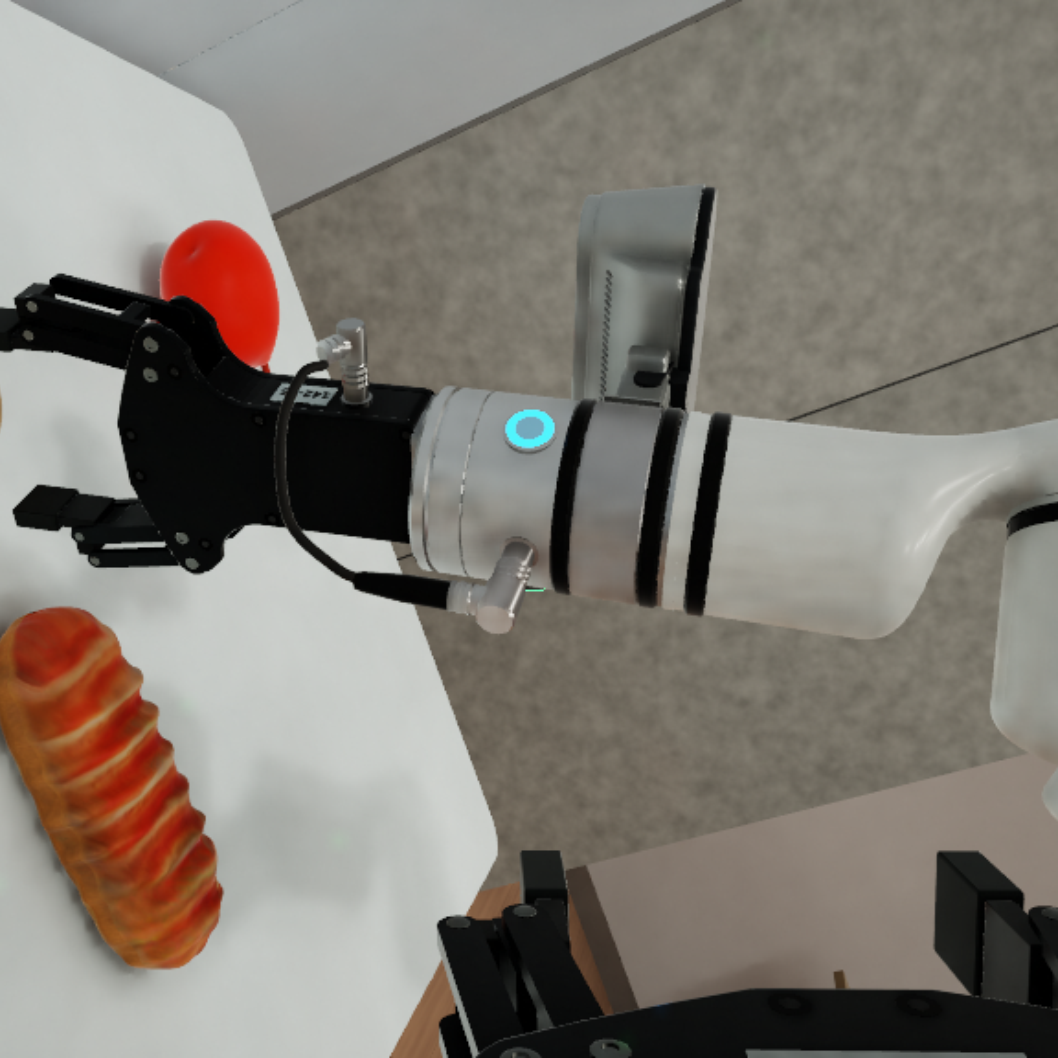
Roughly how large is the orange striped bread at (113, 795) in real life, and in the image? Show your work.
True size ≈ 14.4 cm
Opposite edges: (32, 612), (187, 963)
Size in pixels = √((187 − 32)² + (963 − 612)²) = 384 px
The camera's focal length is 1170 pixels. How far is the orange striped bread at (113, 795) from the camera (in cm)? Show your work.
Depth = focal length × true size / size in pixels = 1170 × 14.4 / 384 = 43.9 cm
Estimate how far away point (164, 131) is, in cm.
75.8
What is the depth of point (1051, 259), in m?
1.073
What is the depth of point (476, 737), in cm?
133.0
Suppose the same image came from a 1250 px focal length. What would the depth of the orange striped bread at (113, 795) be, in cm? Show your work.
Depth = focal length × true size / size in pixels = 1250 × 14.4 / 384 = 46.9 cm
